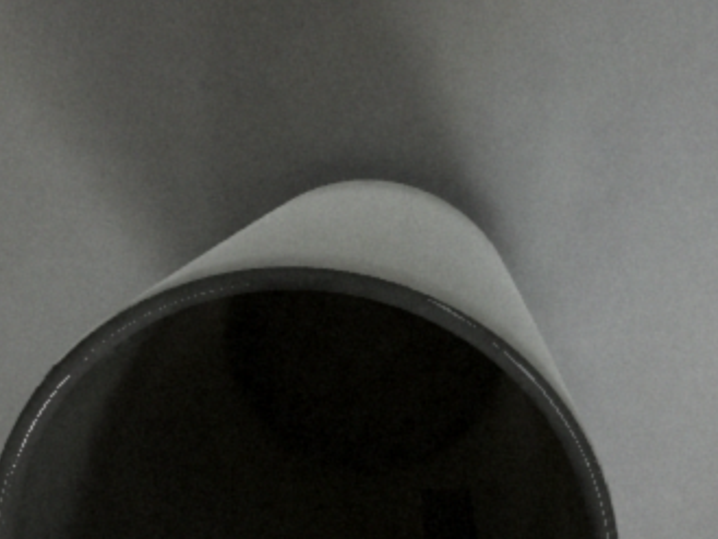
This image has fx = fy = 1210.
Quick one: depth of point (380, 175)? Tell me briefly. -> Point (380, 175) is at a depth of 0.277 metres.
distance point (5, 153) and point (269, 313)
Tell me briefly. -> From point (5, 153) to point (269, 313) it is 0.070 metres.
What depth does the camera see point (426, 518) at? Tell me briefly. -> From the viewpoint of this photo, point (426, 518) is 0.155 metres away.
